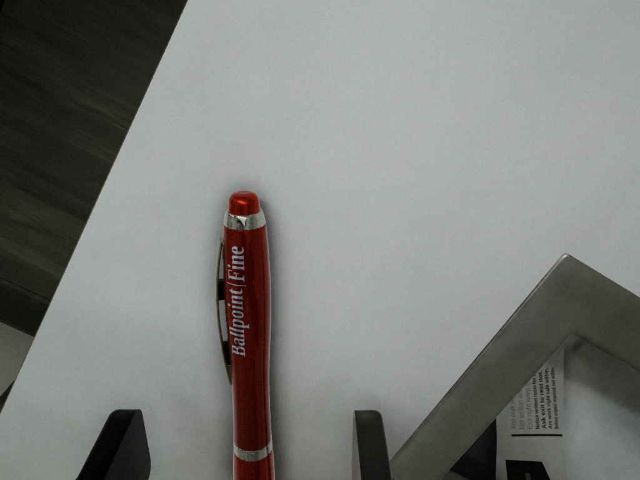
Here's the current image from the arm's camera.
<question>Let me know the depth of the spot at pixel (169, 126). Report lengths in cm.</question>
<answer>It's 13.3 cm away.</answer>
